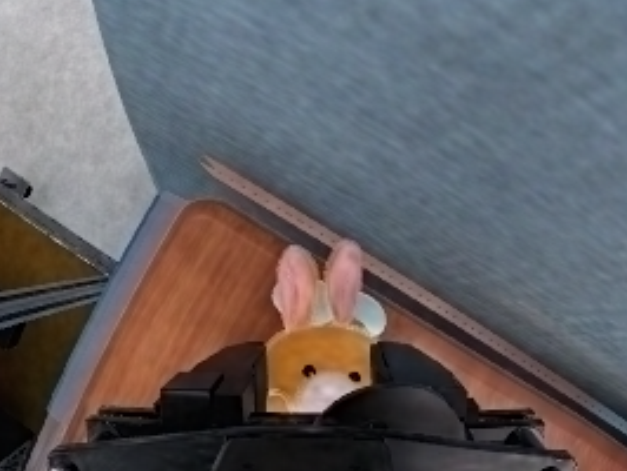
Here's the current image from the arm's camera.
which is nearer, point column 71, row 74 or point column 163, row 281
Point column 163, row 281
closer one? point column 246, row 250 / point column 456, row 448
Point column 456, row 448
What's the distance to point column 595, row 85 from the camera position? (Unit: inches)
Approx. 4.0 inches
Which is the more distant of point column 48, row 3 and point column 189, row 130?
Point column 48, row 3
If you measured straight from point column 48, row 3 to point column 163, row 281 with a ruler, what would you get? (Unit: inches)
Approx. 35.7 inches
